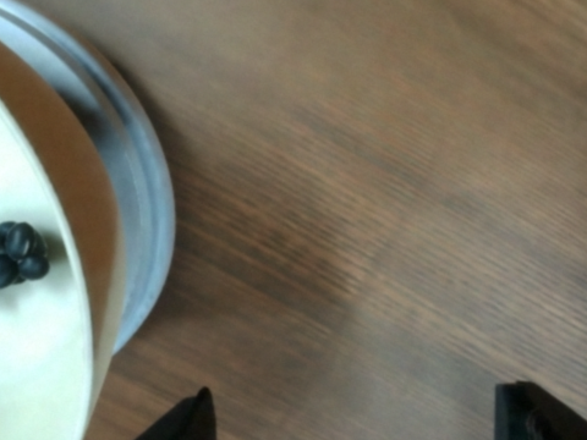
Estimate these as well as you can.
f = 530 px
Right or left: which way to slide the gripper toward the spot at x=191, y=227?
left
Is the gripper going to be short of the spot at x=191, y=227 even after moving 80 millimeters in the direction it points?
yes
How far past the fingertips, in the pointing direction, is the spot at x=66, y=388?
62 millimeters
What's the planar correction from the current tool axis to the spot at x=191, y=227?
left by 62 millimeters; down by 22 millimeters
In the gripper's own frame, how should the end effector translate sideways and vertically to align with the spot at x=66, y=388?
left by 89 millimeters; down by 49 millimeters
